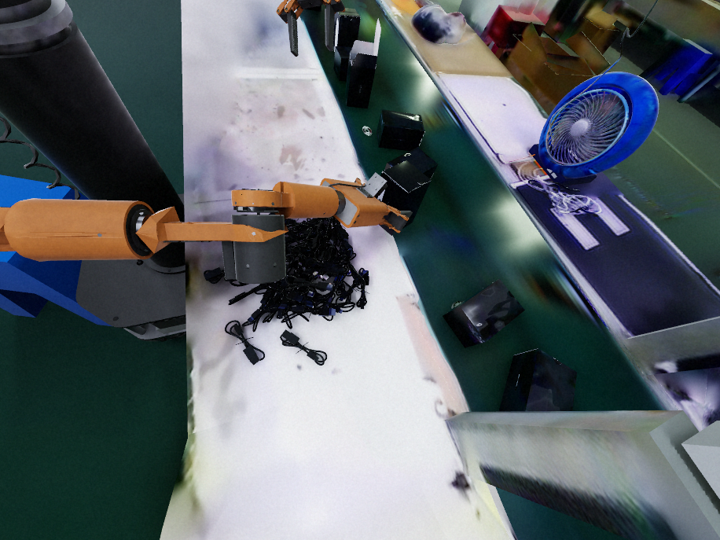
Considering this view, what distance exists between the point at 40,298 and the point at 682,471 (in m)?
1.71

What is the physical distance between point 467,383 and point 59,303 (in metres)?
1.32

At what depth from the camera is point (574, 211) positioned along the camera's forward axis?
2.412 ft

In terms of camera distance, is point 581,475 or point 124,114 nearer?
point 581,475

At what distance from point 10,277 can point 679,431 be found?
4.570ft

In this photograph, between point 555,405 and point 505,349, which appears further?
point 505,349

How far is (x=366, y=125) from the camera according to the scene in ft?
2.59

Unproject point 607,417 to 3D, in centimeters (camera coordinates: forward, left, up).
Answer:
(22.4, -20.7, -12.2)

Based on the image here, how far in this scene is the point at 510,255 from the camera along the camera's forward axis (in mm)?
647

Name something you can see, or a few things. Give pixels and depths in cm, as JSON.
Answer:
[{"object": "closed black box", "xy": [479, 321], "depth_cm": 47.2}, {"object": "white cord", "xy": [571, 202], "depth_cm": 74.4}]

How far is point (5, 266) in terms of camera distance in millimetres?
759

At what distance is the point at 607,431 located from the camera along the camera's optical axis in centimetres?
20.3

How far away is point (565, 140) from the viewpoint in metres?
0.76

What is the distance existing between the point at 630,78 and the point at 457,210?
0.51 metres

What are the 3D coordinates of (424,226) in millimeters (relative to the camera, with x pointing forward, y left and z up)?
(644, -162, 109)

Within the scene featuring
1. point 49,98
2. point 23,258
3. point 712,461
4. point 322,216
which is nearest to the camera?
point 712,461

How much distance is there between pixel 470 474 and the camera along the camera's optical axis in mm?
408

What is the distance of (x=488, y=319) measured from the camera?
477 millimetres
